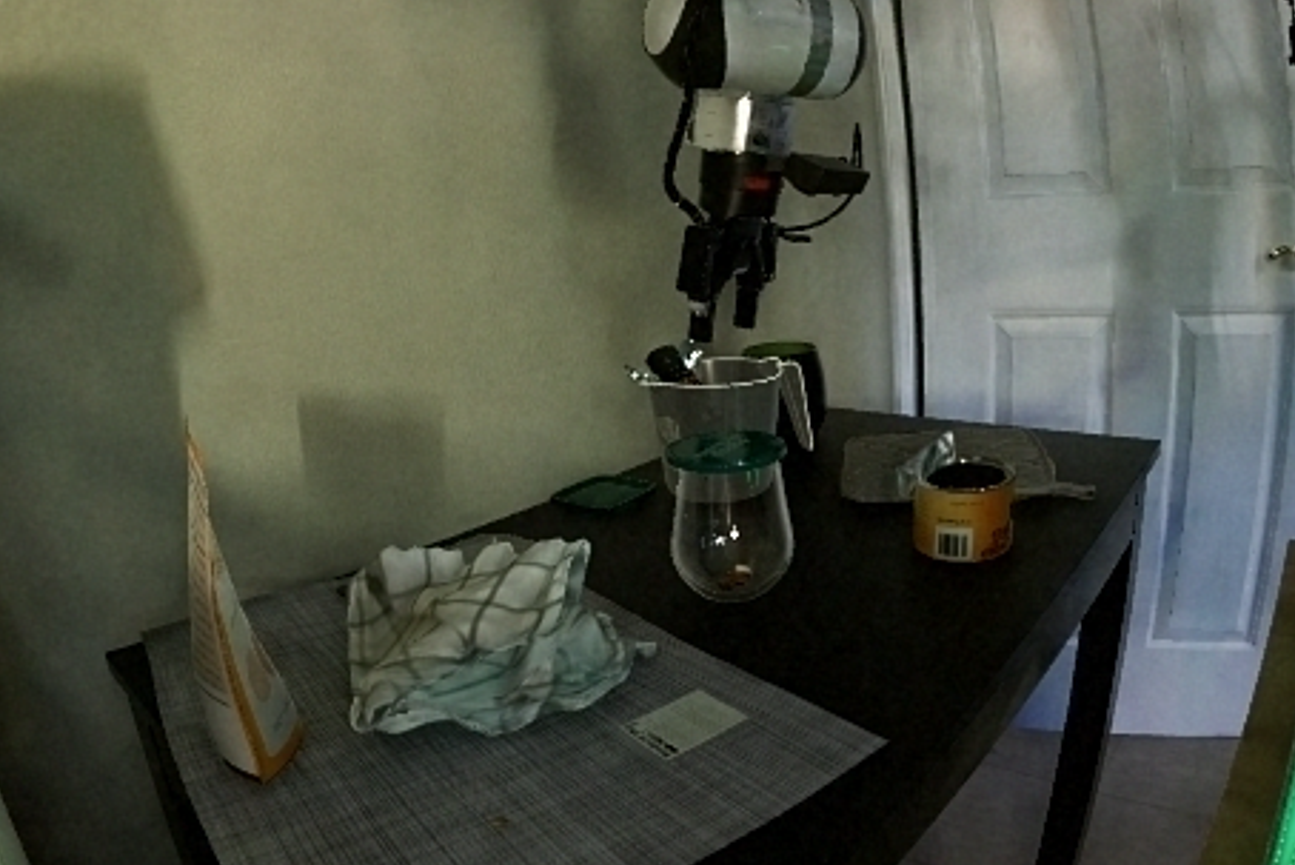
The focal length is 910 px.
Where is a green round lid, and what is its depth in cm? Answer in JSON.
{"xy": [748, 452], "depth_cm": 61.7}
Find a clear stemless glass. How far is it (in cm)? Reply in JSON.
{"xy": [740, 532], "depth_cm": 60.3}
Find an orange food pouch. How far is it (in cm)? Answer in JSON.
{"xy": [255, 717], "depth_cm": 44.3}
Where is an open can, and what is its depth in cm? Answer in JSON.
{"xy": [968, 526], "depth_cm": 62.6}
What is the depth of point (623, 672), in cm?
51.3
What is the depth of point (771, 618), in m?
0.60
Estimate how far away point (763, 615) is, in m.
0.61
